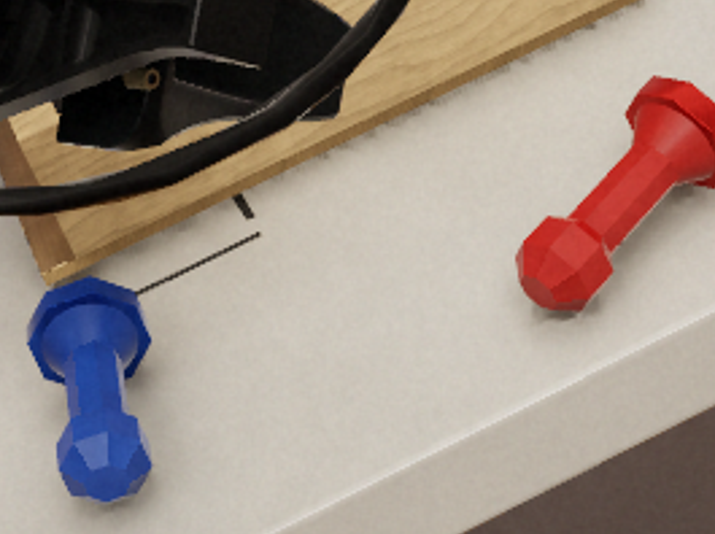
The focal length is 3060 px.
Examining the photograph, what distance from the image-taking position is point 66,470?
2.302 ft

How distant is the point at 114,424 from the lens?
702 mm

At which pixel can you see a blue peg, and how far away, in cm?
(84, 343), 73.3 cm

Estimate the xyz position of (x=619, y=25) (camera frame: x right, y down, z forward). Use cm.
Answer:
(6.9, -6.4, 80.7)

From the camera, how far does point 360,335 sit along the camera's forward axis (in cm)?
73.1

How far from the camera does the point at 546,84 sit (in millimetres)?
796

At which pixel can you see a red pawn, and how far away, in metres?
(694, 141), 0.713 metres

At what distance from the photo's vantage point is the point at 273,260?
774 mm

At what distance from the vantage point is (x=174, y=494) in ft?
2.314

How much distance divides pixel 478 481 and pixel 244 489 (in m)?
0.053

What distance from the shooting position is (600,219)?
703 mm

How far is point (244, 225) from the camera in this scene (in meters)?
0.793

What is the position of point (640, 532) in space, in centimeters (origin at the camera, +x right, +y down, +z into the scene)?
(13.4, 12.6, 145.5)
